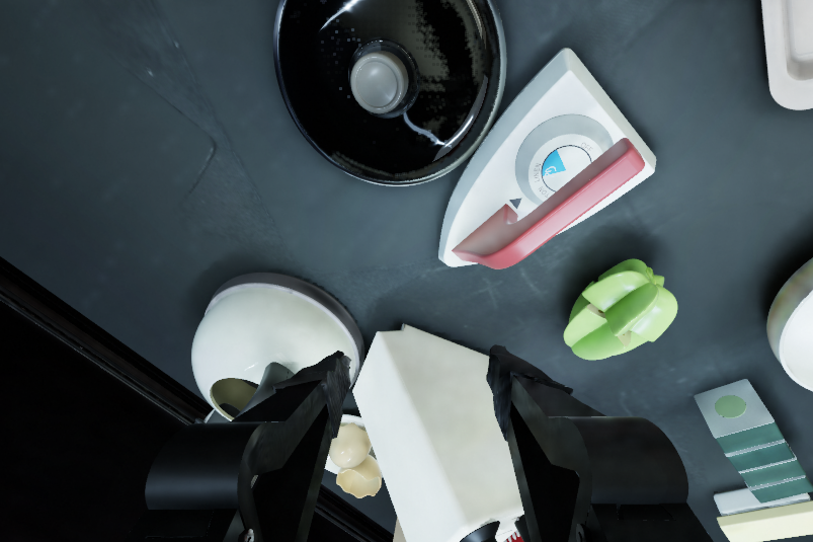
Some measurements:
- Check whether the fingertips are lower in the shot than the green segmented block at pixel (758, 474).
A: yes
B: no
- B
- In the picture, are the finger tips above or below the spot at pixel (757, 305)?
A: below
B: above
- A
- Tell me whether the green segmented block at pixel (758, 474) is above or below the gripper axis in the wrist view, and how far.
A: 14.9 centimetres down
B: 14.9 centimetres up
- A
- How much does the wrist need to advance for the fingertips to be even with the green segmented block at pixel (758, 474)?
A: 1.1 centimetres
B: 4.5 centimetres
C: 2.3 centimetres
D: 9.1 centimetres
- D
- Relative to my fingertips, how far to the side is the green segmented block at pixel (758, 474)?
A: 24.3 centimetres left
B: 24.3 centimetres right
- B
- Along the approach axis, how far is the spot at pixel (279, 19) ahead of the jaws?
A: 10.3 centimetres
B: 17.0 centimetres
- A
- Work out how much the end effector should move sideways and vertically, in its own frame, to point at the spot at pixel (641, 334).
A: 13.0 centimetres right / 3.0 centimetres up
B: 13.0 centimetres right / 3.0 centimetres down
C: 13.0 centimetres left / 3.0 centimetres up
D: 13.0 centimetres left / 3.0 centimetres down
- B
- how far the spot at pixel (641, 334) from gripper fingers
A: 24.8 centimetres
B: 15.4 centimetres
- B
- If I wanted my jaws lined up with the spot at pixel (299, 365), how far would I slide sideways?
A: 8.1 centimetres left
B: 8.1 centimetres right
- A
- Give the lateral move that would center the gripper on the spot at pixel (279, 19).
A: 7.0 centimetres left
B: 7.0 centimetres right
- A
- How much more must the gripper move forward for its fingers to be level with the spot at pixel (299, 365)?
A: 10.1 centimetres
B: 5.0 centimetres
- A
